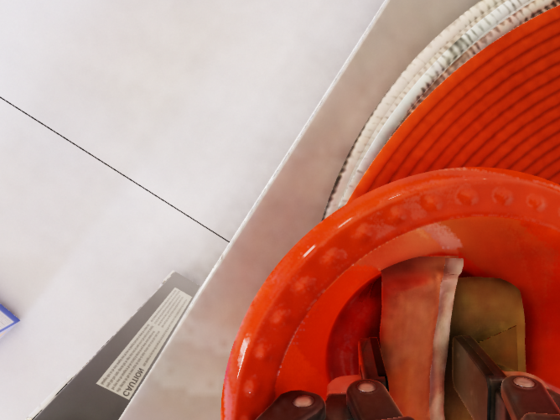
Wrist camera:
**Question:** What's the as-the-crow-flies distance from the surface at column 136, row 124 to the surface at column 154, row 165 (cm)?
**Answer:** 4.4 cm

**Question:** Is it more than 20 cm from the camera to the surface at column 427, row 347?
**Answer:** nope

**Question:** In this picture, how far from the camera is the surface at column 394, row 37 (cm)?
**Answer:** 16.6 cm

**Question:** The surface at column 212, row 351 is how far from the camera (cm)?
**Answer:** 17.4 cm

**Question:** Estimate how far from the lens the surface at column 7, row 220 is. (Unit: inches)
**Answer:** 18.4 in

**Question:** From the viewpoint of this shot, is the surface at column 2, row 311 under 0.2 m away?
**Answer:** nope

